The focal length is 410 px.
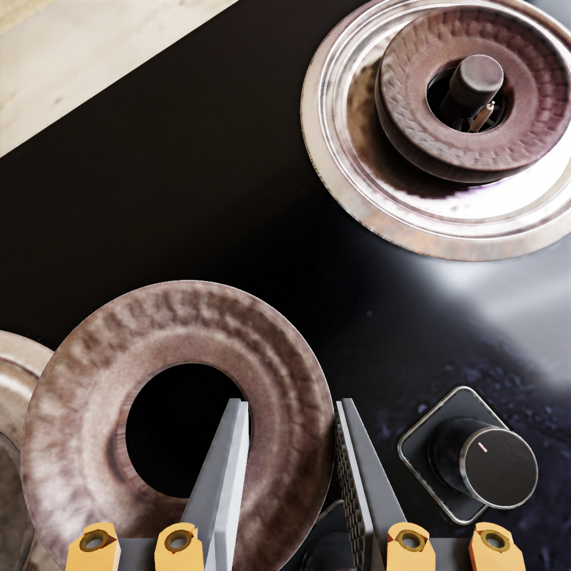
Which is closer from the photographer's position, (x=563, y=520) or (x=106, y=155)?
(x=563, y=520)

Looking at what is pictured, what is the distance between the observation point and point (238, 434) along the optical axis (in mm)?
141

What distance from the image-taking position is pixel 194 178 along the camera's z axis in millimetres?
270

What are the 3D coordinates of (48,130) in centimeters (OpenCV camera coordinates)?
(-16.2, -10.6, 27.9)

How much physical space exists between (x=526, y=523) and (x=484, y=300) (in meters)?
0.123

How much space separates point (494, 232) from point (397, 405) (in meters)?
0.123

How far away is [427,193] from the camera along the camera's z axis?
0.265m

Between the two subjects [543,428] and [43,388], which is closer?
[43,388]

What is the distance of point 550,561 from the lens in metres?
0.217

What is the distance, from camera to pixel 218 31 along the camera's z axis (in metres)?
0.297

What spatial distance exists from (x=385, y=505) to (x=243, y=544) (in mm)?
70

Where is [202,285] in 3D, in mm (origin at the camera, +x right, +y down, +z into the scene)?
(-34, 0, 170)

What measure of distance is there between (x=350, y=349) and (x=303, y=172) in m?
0.119

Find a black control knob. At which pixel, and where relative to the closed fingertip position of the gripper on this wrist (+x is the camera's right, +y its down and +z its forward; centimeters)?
[494,450], offset (9.5, 2.1, 2.5)

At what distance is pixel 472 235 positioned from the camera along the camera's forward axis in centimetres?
25.4

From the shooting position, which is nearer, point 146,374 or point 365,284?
point 146,374

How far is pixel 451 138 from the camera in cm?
25.3

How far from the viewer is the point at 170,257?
0.257 metres
